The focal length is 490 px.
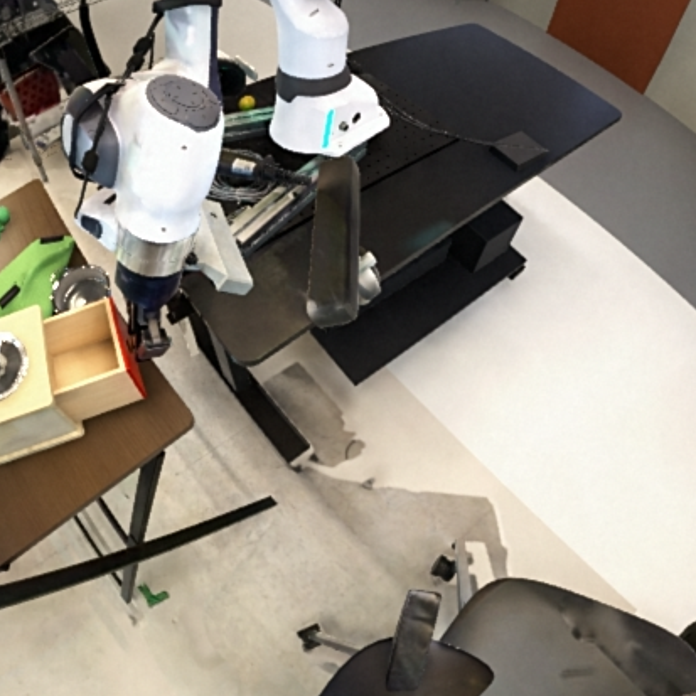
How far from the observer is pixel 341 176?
16.66 inches

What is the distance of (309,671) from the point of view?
1.05 meters

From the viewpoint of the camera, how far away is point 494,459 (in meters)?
1.38

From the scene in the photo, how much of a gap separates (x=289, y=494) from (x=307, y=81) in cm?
101.1

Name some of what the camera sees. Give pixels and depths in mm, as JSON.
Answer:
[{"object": "pot lid", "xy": [7, 354], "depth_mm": 509}, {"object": "wooden box", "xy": [59, 359], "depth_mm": 620}]

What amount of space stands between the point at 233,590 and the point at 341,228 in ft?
3.53

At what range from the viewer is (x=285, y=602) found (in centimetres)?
113.5

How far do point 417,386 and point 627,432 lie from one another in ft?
2.46

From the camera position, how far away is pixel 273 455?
132.7cm

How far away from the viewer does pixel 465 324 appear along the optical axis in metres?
1.61

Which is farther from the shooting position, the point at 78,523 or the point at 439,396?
the point at 439,396

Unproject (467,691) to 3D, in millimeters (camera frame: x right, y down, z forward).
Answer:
(112, 349, 399)

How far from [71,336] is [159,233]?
0.30 metres

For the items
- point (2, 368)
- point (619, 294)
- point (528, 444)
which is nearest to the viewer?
point (2, 368)

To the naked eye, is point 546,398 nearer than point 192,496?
No

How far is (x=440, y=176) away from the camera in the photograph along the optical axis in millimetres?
873

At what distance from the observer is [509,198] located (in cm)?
195.5

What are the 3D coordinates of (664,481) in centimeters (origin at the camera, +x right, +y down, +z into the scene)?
(104.9, 48.3, 137.1)
